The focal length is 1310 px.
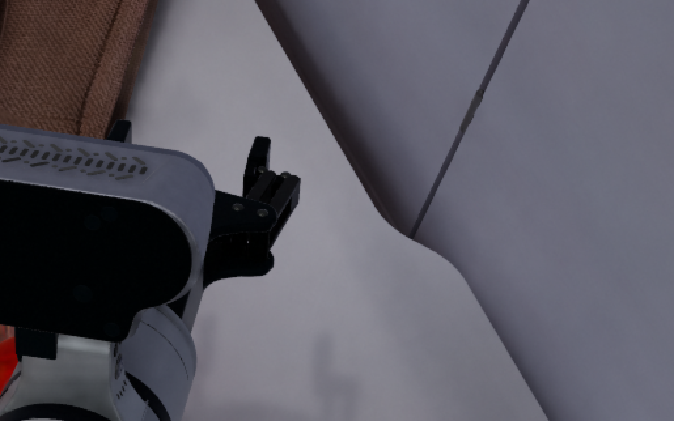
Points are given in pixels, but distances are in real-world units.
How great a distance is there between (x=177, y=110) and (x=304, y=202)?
0.096 metres

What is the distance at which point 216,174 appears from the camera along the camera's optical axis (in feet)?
2.565

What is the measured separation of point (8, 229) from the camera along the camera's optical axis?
0.350 metres

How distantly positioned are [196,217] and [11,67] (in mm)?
455

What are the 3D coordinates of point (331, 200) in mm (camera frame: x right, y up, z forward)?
(-3, 6, 783)

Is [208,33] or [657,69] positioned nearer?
[657,69]

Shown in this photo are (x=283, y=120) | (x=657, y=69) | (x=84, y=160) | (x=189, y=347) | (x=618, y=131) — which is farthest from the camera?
(x=283, y=120)

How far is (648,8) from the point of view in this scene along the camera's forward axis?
0.477 meters

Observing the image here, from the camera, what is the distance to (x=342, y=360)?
0.748 meters

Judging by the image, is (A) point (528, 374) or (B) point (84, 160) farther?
(A) point (528, 374)

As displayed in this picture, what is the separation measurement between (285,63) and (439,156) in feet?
0.450

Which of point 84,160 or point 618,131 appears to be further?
point 618,131

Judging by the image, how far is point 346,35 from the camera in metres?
0.777

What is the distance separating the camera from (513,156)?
0.639 metres

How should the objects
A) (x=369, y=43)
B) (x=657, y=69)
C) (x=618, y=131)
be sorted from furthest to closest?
(x=369, y=43)
(x=618, y=131)
(x=657, y=69)

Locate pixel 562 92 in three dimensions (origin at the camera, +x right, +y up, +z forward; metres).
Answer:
(0.097, 0.051, 0.565)

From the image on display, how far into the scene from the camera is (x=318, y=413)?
0.736 m

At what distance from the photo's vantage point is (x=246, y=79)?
0.807 meters

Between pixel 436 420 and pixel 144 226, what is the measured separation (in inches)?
16.79

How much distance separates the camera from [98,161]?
0.363 meters

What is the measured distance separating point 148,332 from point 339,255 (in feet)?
1.164

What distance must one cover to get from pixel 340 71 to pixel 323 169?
0.220 feet

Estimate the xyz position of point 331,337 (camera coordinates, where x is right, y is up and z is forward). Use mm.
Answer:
(-3, -74, 752)
